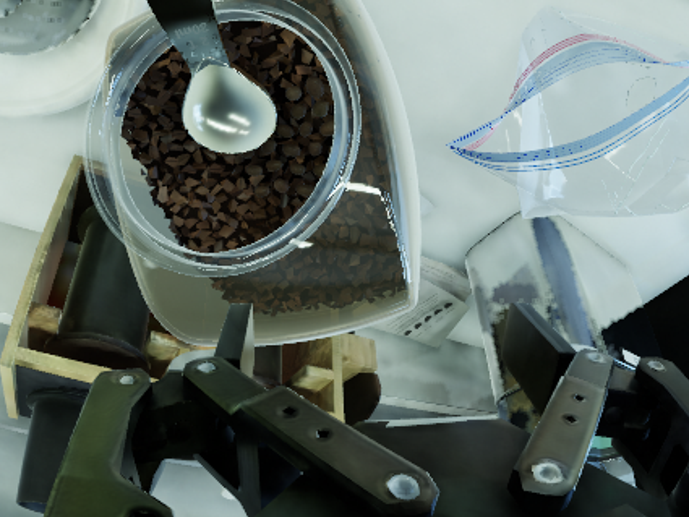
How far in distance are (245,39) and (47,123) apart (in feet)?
0.765

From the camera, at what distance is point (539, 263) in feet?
1.421

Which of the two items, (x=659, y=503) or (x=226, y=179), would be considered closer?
(x=659, y=503)

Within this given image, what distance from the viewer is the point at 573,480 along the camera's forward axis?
7.2cm

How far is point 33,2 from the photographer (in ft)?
0.799

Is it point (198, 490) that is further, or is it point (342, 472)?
point (198, 490)

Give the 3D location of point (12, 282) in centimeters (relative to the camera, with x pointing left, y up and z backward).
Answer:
(31.8, -1.9, -39.8)

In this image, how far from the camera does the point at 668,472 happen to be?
0.100 meters

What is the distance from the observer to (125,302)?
1.123 ft

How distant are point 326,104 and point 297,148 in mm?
35

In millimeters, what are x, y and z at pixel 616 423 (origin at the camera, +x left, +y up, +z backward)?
(-77, -43, -117)

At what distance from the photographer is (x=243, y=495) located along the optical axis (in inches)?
3.88

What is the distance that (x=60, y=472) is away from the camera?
71 mm

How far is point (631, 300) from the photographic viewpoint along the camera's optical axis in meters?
0.499

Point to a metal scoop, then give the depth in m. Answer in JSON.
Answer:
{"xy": [222, 91], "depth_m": 0.242}

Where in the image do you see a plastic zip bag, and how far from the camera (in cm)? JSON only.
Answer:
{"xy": [688, 158], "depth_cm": 30.8}

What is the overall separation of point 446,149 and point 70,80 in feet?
0.995

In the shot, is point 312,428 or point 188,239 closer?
point 312,428

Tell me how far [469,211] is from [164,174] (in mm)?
300
